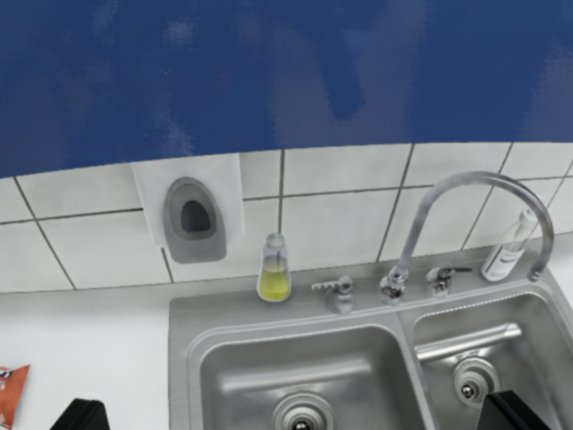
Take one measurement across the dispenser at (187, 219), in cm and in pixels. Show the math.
True size ~ 7.4 cm
Endpoints: (163, 222), (222, 217)
Size in the image = sqrt((222 - 163)**2 + (222 - 217)**2) = 59 px
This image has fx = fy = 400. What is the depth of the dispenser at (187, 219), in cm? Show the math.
Distance = focal length * true size / size in the image = 400 * 7.4 / 59 = 50.2 cm
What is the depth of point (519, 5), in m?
0.072
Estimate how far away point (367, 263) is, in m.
0.789
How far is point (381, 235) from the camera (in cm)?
73.1
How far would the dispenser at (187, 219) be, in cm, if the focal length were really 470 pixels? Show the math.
Distance = focal length * true size / size in the image = 470 * 7.4 / 59 = 58.9 cm
